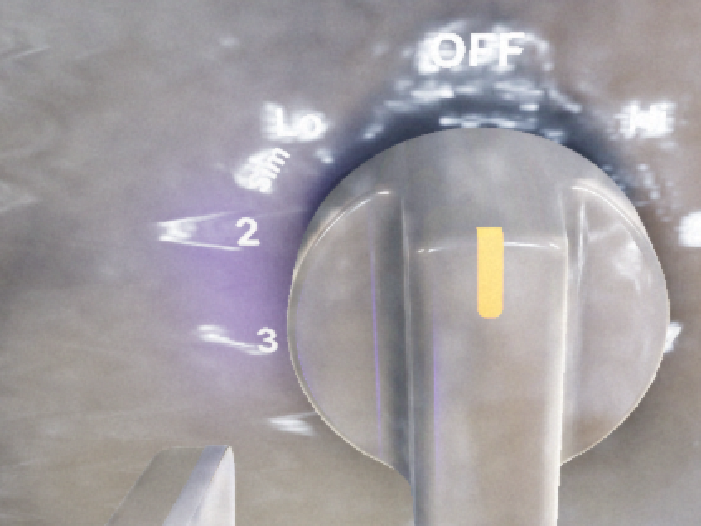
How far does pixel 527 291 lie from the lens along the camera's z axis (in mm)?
129

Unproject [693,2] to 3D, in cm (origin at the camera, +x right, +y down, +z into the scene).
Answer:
(4.3, -3.3, 14.8)

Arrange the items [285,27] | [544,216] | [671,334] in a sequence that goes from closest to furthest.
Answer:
[544,216] → [285,27] → [671,334]

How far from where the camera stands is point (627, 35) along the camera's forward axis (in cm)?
15.0

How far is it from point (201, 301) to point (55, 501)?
4.7 centimetres

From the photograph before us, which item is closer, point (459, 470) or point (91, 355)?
point (459, 470)

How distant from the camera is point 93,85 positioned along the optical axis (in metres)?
0.157

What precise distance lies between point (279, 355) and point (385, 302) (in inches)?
1.21

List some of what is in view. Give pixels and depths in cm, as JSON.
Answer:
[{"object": "stove knob", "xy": [453, 334], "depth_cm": 13.2}]

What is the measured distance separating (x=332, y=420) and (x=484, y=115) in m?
0.046

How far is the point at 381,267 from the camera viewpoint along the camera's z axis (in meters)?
0.150

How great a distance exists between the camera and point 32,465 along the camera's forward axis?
19.0cm

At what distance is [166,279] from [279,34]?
0.134 ft

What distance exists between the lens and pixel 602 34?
0.150 meters

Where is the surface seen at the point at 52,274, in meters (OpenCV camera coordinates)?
(-0.043, 0.002, 0.172)

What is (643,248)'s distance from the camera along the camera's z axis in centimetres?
14.8

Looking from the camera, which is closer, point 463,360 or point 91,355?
point 463,360

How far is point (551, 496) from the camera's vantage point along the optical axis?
143mm
